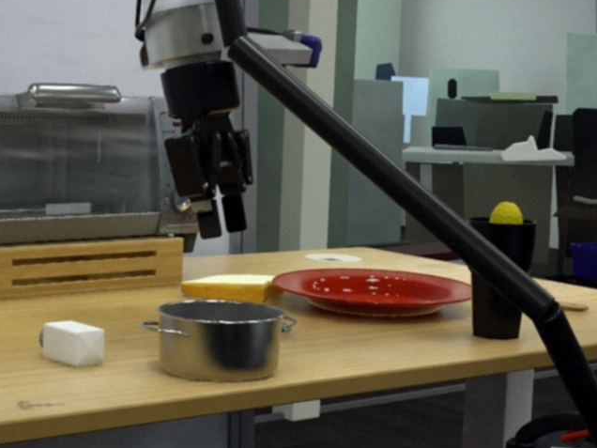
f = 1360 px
Input: What's the length of the vector from the silver metal pot seen at (213, 343) to the red plate seen at (397, 290)? Round it.
Output: ~0.6 m
Input: For this image, determine the depth of the silver metal pot seen at (213, 343). Round it.
Output: ~1.2 m
Input: I wonder if the red plate seen at (397, 290) is further away from the camera than the white bottle seen at (56, 344). (Y/N)
Output: Y
Input: For my depth test, please say which of the wooden slatted stand seen at (68, 264) and point (197, 201) is the farther object.
Output: the wooden slatted stand seen at (68, 264)
